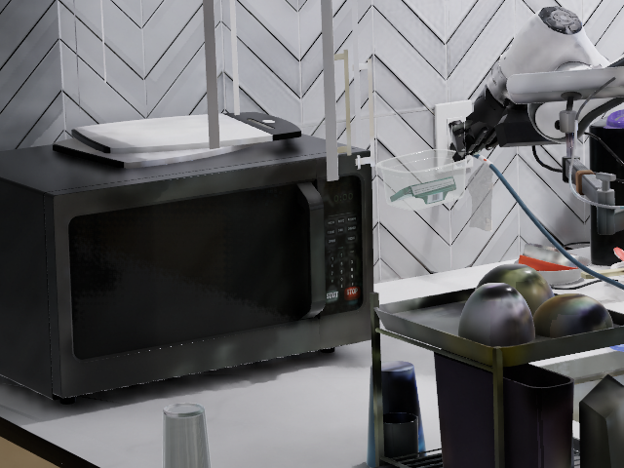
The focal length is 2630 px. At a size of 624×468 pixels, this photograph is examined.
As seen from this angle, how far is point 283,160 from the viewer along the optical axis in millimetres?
3993

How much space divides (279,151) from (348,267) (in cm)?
20.9

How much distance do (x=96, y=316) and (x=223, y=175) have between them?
28.8 centimetres

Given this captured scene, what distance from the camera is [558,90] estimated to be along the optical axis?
3578mm

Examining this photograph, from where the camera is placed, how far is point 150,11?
4303 millimetres

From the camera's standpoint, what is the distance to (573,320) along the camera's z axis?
10.658ft

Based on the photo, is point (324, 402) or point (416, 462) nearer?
point (416, 462)

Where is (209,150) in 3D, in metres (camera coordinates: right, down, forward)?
(-0.157, -0.128, 4.032)

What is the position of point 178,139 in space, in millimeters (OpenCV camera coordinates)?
(-206, -145, 4071)

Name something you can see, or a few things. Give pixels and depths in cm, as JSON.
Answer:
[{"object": "power cable", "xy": [525, 208], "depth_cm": 448.2}, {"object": "tumbler", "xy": [190, 435], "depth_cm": 343.9}, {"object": "black microwave", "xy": [231, 239], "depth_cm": 394.8}, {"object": "small cutting board", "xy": [144, 133], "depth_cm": 413.6}, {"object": "wooden utensil", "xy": [616, 271], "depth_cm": 440.8}, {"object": "clear container", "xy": [411, 174], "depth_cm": 424.1}]

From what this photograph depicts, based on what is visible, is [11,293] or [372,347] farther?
[11,293]

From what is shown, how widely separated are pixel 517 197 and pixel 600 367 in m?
0.497

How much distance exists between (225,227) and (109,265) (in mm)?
201

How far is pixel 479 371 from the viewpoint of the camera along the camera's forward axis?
3.223 metres

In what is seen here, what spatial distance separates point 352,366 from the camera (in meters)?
4.070

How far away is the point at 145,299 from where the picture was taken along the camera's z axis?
12.742 feet

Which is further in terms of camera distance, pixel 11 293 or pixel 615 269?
pixel 615 269

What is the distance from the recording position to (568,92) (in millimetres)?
3578
